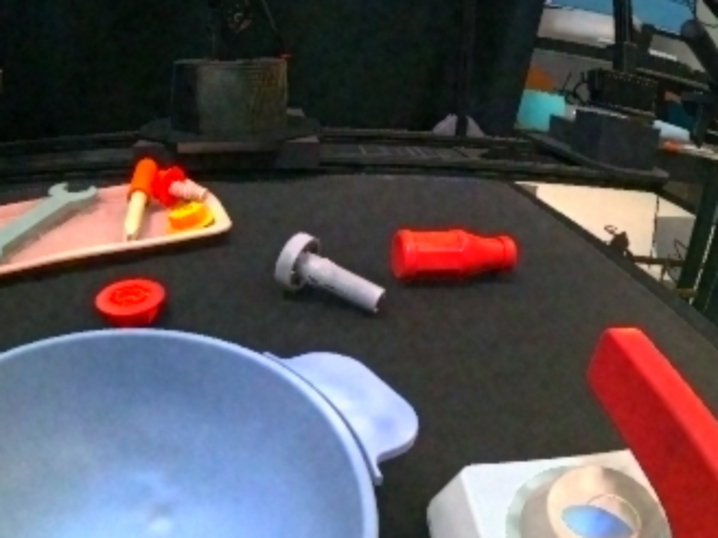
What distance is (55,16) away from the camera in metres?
0.529

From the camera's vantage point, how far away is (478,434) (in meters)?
0.177

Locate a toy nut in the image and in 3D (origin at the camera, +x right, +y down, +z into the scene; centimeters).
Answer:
(200, 217), at (-11.0, -3.6, 32.4)

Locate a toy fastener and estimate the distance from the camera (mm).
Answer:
[292,263], 249 mm

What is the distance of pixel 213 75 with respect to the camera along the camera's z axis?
0.434 meters

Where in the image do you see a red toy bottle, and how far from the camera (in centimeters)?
(414, 263), 27.4 centimeters

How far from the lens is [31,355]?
11.5 centimetres

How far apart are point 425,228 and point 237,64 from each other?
0.244 m

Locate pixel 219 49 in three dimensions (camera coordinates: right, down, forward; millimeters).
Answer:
(-135, -221, 438)

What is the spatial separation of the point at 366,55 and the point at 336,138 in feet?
0.451

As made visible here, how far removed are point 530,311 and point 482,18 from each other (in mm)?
571

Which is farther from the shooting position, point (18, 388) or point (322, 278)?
point (322, 278)

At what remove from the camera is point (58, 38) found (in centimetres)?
54.8

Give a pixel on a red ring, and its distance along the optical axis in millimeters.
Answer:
(143, 294), 229 millimeters

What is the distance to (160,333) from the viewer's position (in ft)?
0.421

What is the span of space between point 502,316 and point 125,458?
7.95 inches

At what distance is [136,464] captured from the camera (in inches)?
5.27

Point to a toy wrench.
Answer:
(27, 221)

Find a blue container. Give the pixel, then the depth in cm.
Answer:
(136, 510), 12.6 cm

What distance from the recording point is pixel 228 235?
340 mm

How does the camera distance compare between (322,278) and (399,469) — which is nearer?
(399,469)

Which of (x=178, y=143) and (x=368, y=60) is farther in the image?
(x=368, y=60)

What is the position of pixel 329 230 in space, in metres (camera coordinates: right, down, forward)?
(-0.022, -0.028, 0.359)
